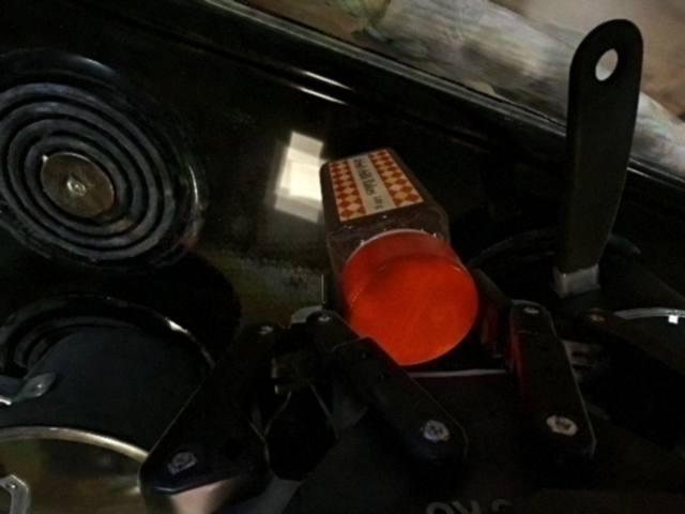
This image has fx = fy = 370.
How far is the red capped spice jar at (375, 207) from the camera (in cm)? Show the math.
Physical span ~ 5.2 cm
Edge pixels: (324, 222), (428, 192)
Apparent span = sqrt((428 - 324)**2 + (222 - 192)**2) = 108 px
Distance from the camera = focal length * physical span / apparent span = 370 * 5.2 / 108 = 17.8 cm
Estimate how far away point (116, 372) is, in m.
0.322
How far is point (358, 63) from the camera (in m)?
0.262
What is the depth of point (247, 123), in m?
0.286
